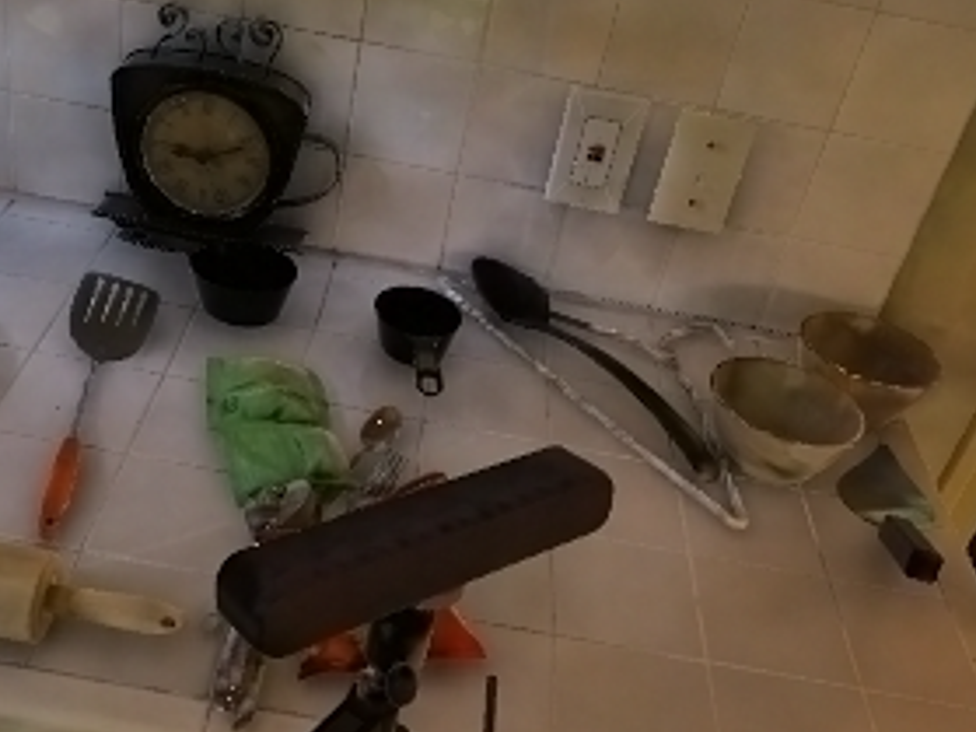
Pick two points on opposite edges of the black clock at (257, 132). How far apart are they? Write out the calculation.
Real size ~ 21.5 cm
Edge pixels: (112, 111), (339, 144)
Size in the image = sqrt((339 - 112)**2 + (144 - 111)**2) = 229 px
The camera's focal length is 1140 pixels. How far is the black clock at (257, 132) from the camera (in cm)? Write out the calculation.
Distance from the camera = focal length * real size / size in the image = 1140 * 21.5 / 229 = 107.0 cm
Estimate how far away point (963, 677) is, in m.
0.831
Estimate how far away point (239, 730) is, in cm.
69.0
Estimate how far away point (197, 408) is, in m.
0.939
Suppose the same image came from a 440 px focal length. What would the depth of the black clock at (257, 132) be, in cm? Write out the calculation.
Distance from the camera = focal length * real size / size in the image = 440 * 21.5 / 229 = 41.3 cm
